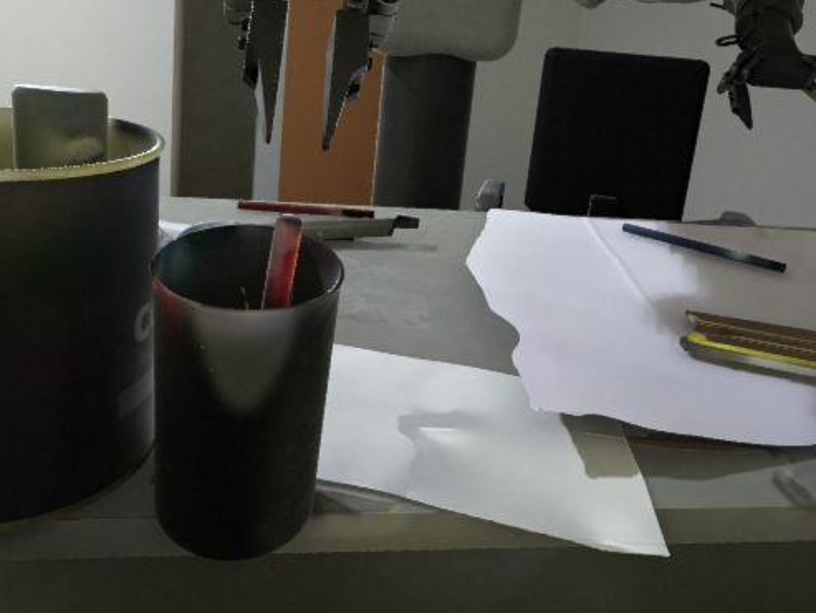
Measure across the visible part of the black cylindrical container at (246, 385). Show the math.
Real span ≈ 12.4 cm
Opposite edges: (246, 223), (246, 559)
Span in pixels = 559 - 223 = 336 px
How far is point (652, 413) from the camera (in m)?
0.384
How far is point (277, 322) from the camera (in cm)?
25.3
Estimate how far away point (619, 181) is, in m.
2.038
